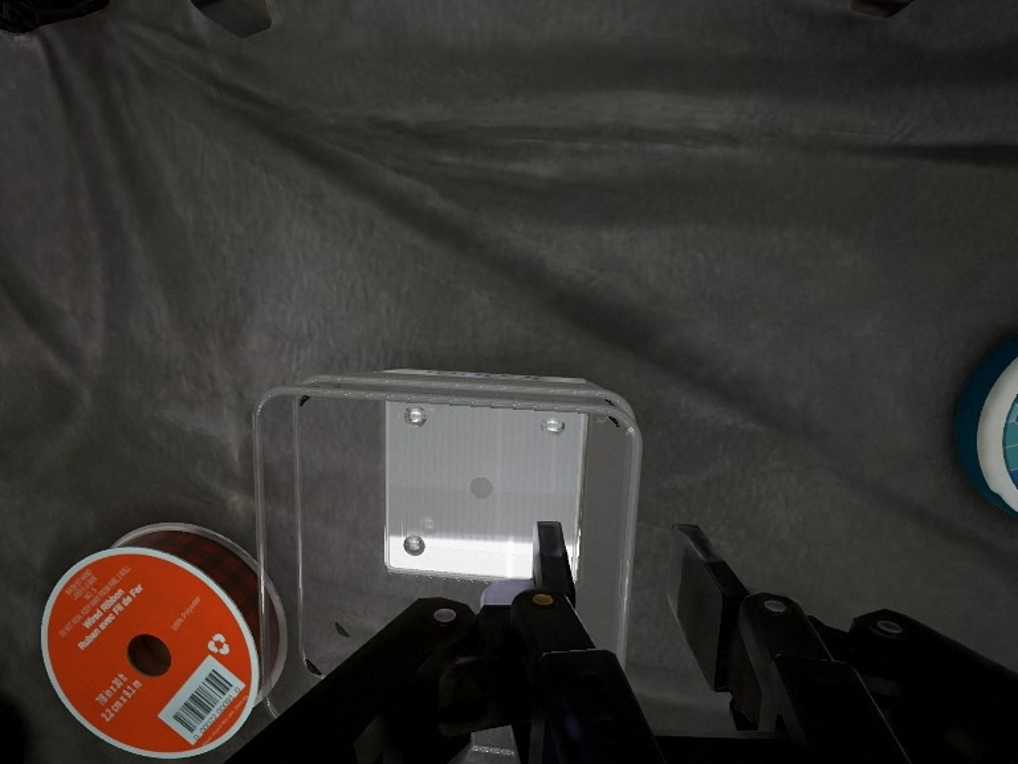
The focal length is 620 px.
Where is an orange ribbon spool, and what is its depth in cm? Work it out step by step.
Location: (142, 687)
Endpoints: (146, 525), (155, 757)
Size in the image = sqrt((155 - 146)^2 + (757 - 525)^2) = 232 px
Physical size ≈ 10.1 cm
Distance = focal length * physical size / size in the image = 620 * 10.1 / 232 = 27.0 cm
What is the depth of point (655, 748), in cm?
7.7
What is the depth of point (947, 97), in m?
0.211
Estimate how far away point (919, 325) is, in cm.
23.2
